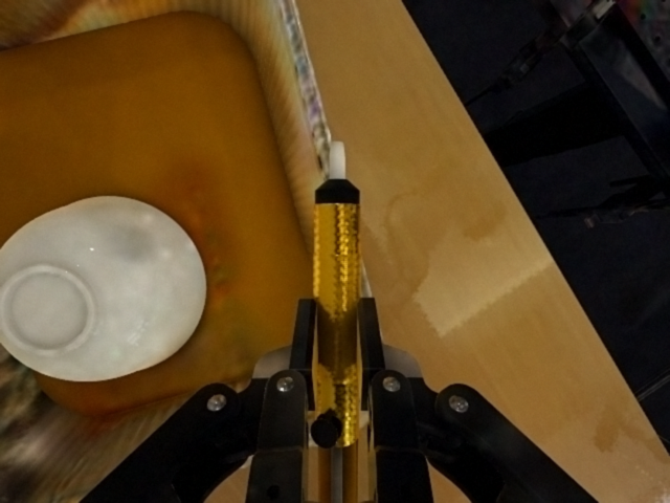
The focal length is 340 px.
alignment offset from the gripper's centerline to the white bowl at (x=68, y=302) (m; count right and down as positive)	(-0.143, 0.017)
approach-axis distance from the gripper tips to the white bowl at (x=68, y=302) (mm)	30
